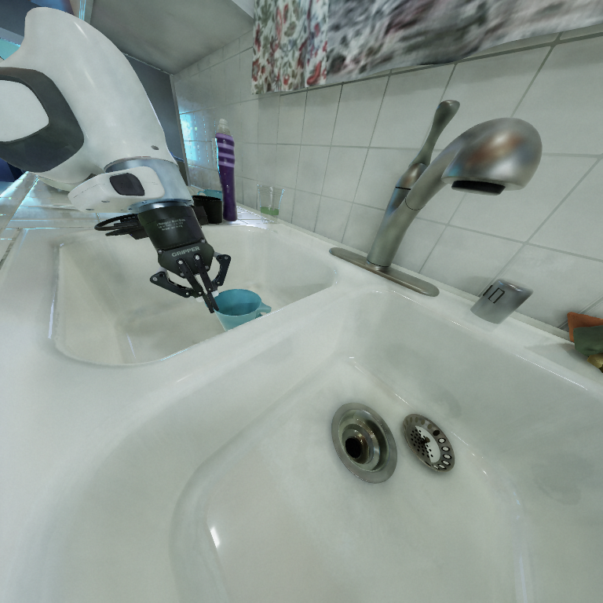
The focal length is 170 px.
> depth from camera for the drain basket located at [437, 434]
About 32.5cm
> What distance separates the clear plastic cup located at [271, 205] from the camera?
About 57.6cm
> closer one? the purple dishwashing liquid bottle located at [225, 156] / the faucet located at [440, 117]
The faucet
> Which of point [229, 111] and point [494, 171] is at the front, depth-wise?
Point [494, 171]
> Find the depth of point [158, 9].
About 50.2cm
